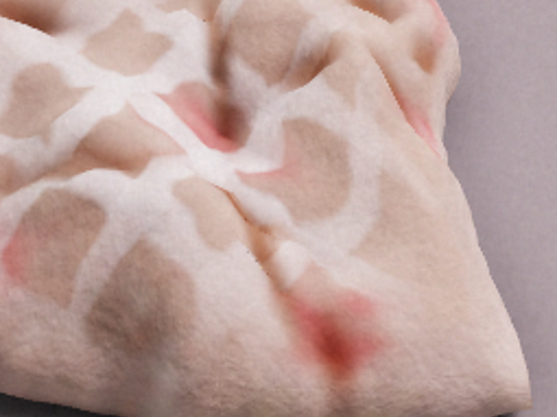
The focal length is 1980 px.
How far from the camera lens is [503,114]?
333mm

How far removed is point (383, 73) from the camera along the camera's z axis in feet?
1.004

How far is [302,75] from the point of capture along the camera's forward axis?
30.6 centimetres

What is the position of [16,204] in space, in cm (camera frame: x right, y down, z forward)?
(-3.8, -0.1, 29.1)

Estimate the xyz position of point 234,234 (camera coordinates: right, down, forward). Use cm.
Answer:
(-0.6, 0.4, 28.1)

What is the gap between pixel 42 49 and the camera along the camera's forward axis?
0.306 m

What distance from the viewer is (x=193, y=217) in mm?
279

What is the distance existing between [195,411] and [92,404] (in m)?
0.018

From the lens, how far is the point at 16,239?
0.290 m

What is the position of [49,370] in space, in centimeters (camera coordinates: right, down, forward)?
(-3.3, 2.3, 28.9)

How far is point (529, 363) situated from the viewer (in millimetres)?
303

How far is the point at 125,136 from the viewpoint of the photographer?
289mm

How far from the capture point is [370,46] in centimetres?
30.5
